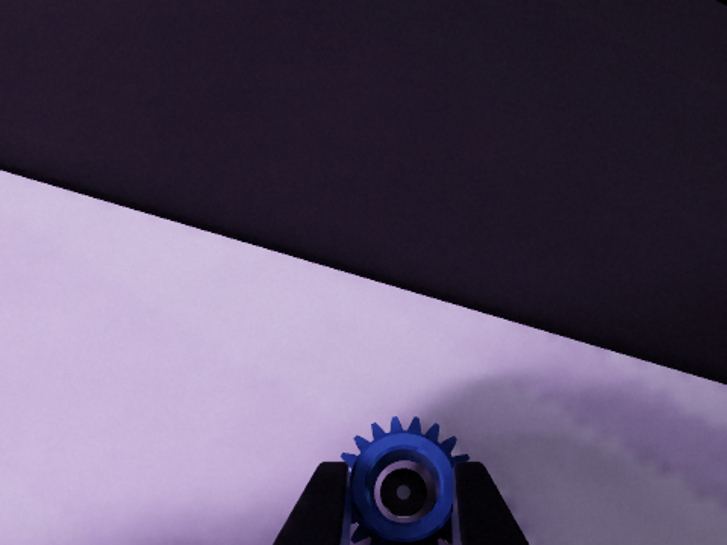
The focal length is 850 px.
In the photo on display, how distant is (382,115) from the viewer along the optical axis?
0.186 metres

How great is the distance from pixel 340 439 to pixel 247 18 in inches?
3.87

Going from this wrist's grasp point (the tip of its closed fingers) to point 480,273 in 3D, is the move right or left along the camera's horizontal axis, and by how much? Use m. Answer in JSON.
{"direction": "right", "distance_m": 0.020}

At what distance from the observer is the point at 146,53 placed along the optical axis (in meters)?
0.193

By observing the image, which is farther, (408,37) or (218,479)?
(408,37)

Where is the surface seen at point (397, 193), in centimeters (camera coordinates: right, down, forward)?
(0.7, -1.7, 18.1)

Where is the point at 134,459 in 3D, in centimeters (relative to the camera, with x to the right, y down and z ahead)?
(-4.3, 3.5, 16.1)

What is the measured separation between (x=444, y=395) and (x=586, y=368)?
0.028 metres

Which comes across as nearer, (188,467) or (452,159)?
(188,467)

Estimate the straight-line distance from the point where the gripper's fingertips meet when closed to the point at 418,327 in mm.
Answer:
47

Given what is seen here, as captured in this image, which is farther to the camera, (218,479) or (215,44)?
(215,44)

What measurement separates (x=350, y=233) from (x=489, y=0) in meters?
0.065

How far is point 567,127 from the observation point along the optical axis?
184 mm

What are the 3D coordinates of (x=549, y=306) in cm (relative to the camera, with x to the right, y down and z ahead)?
(3.8, 0.7, 17.2)

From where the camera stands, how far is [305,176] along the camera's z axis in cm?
18.3

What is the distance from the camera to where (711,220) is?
0.579ft

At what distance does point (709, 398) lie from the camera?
159mm

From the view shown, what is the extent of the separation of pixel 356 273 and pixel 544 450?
0.052 m

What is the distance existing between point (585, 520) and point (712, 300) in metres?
0.053

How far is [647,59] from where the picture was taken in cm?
18.8

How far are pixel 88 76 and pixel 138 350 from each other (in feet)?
0.218

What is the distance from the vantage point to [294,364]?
0.540 ft

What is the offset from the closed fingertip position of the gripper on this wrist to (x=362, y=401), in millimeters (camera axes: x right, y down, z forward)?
(-5, -6, 39)

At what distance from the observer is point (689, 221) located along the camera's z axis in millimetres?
176
